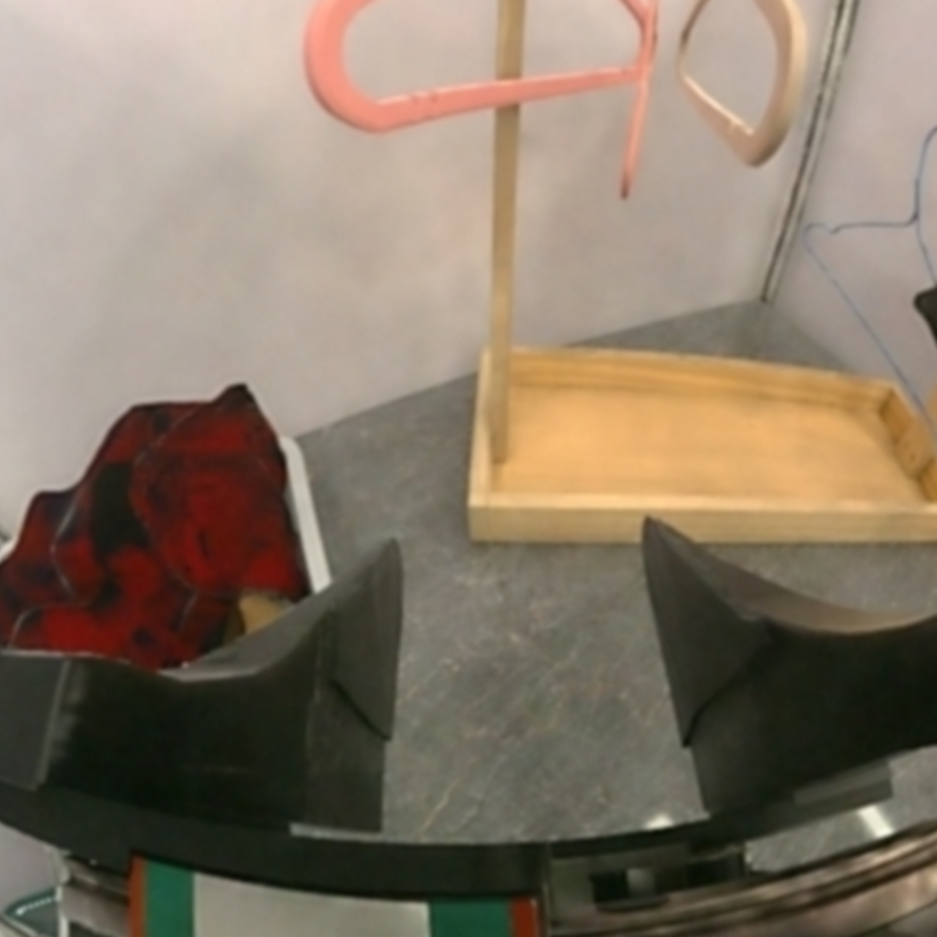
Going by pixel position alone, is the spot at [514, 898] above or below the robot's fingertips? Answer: below
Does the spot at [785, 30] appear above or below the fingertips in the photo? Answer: above
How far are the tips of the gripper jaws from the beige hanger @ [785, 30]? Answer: around 19.5 centimeters
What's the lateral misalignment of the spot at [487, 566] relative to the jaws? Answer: left by 2.7 centimeters
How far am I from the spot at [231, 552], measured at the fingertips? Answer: around 24.0 centimeters
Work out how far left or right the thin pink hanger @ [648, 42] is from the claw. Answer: right by 7.4 centimeters
